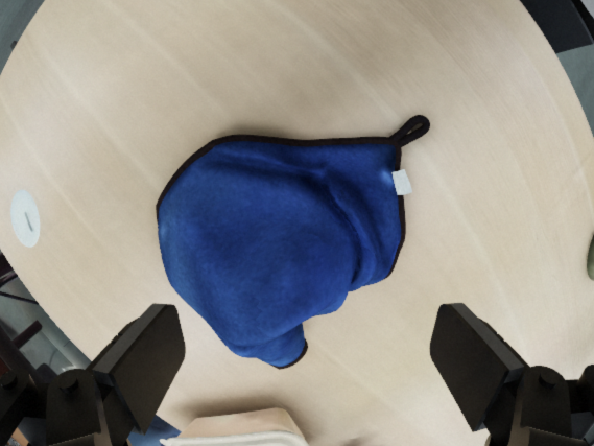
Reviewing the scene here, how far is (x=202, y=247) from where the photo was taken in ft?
0.586

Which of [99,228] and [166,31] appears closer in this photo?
[166,31]

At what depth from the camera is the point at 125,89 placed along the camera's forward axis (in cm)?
20.3

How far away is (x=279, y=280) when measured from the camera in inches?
6.17

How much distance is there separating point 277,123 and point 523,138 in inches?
9.46

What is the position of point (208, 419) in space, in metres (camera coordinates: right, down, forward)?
(-0.114, 0.242, 0.274)

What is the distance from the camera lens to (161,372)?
0.065 m

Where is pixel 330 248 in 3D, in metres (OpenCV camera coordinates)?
(0.021, 0.015, 0.170)

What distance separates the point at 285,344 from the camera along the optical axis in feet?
0.642

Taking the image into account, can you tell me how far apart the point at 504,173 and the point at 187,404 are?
1.466ft

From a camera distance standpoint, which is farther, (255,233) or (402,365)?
(402,365)

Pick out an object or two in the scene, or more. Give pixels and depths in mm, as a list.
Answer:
- blue cloth [223, 253]: 173 mm
- white round disc [30, 229]: 231 mm

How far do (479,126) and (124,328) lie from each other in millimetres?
285

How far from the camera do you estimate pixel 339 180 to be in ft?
0.668

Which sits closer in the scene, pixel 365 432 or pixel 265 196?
pixel 265 196

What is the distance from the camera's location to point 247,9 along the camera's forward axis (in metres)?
0.189

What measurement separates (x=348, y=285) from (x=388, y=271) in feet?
0.162

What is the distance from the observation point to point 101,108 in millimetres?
206
